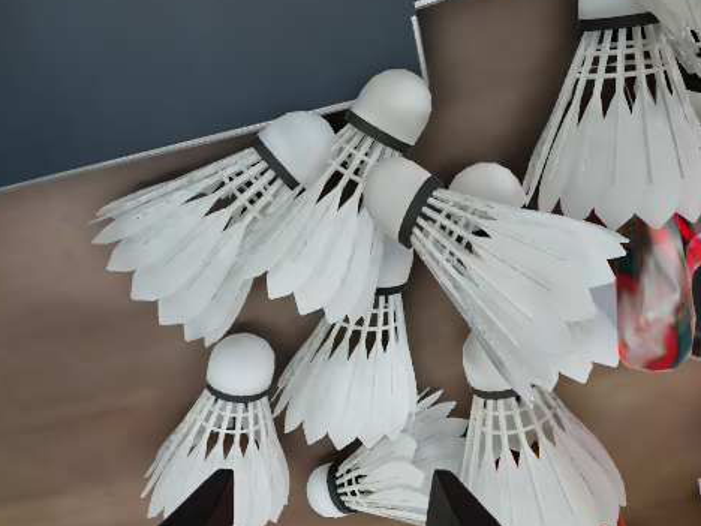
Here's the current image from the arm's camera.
pixel 63,514 depth beyond pixel 17,363 (cm): 6
distance the white shuttlecock at pixel 249,381 to pixel 63,514 (cm): 17
camera depth of the white shuttlecock at pixel 249,381 (cm): 23
distance from camera to pixel 68,450 (cm): 29
